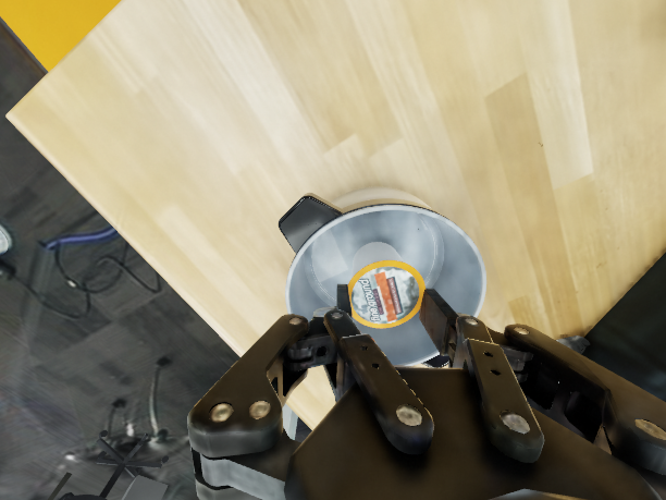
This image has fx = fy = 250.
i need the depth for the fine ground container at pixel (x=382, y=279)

15.4 centimetres

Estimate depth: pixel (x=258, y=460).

6.4 centimetres

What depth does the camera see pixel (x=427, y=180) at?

18.8 centimetres

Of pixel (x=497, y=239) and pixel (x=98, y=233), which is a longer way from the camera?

Pixel (x=98, y=233)

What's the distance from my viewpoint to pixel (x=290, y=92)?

16.4 centimetres

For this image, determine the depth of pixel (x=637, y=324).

21.3 centimetres

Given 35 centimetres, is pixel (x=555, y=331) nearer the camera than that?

Yes

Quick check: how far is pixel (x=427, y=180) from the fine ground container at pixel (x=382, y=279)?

8.7 centimetres

